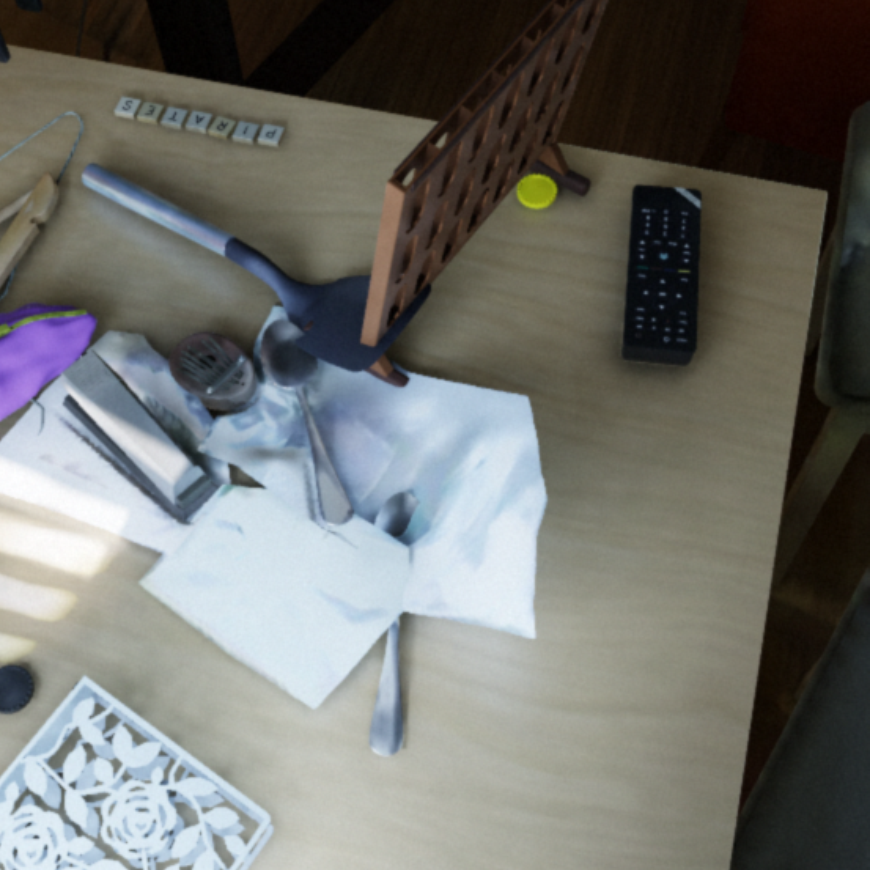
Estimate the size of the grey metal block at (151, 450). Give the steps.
True size ≈ 13.9 cm
Opposite edges: (67, 366), (204, 503)
Apparent size = sqrt((204 - 67)^2 + (503 - 366)^2) = 194 px
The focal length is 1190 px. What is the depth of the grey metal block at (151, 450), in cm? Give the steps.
Distance from the camera = focal length * true size / apparent size = 1190 * 13.9 / 194 = 85.3 cm
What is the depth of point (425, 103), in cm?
206.2
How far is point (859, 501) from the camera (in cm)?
166.0
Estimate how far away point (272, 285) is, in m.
0.94
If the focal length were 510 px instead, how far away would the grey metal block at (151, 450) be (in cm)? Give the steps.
Distance from the camera = focal length * true size / apparent size = 510 * 13.9 / 194 = 36.5 cm
